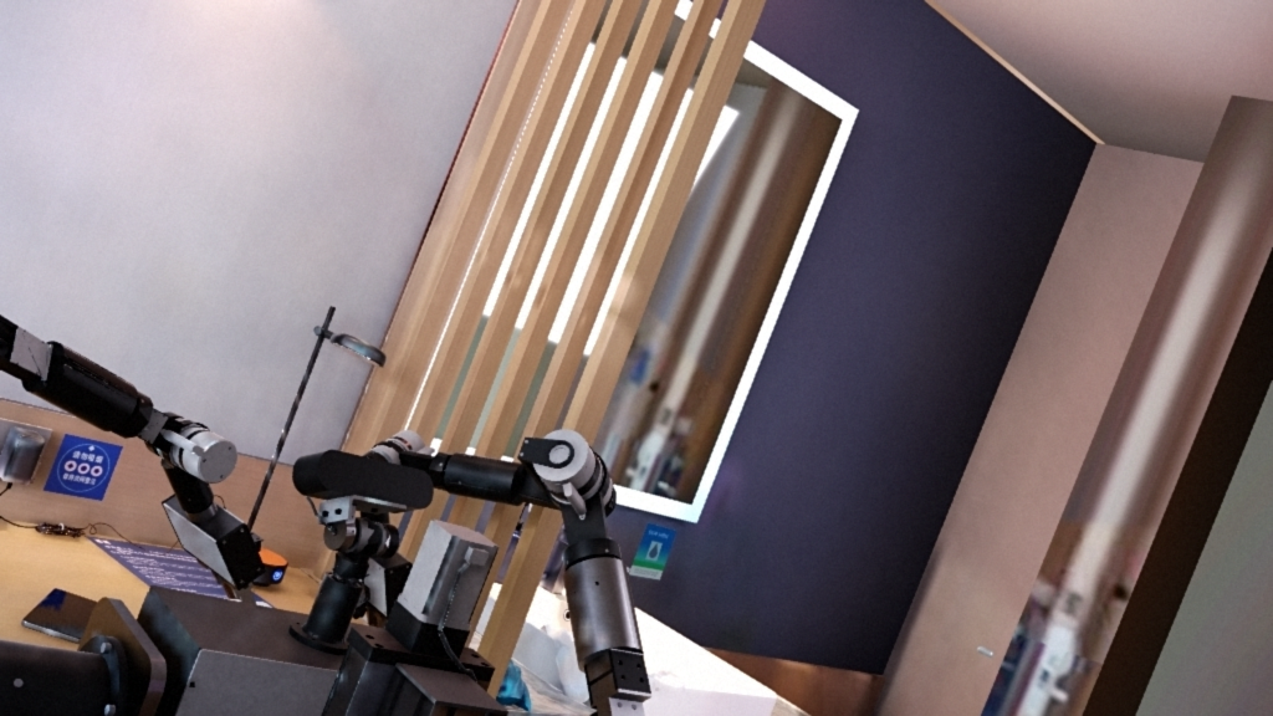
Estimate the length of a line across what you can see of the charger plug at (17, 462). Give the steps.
Physical size ≈ 9.2 cm
Endpoints: (7, 488), (30, 430)
Apparent size = √((30 - 7)² + (488 - 430)²) = 62 px
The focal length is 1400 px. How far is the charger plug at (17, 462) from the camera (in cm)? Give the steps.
Distance from the camera = focal length · physical size / apparent size = 1400 · 9.2 / 62 = 207.7 cm
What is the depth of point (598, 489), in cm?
190.1
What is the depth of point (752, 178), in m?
2.986
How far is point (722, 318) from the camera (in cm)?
304.5
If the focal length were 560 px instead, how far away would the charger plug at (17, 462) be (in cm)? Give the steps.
Distance from the camera = focal length · physical size / apparent size = 560 · 9.2 / 62 = 83.1 cm
